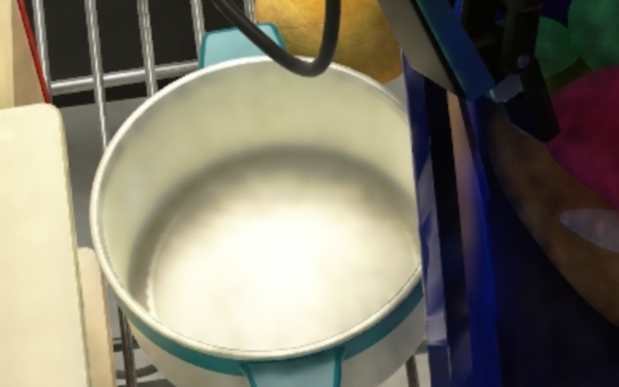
1. How far is the plush vegetable at (618,115) from the spot at pixel (56,289) (cm)? Leave out the unit.
20
2. Say the depth of the plush vegetable at (618,115). In cm, please. Leave out the unit.
141
3. In this picture, how far from the camera is the spot at pixel (40,276) (cm)? Leave out the unit.
138
4. From the camera, how far is the spot at pixel (98,284) (cm)? Leave out the unit.
149
5. What's the z-distance of the spot at pixel (299,314) from the camera (cm)? Leave out the unit.
149
6. What's the depth to the spot at pixel (283,274) (cm)? Leave out the unit.
150
7. From where this photo was taken, how far away is the spot at pixel (541,168) (cm)? Leave out the unit.
146
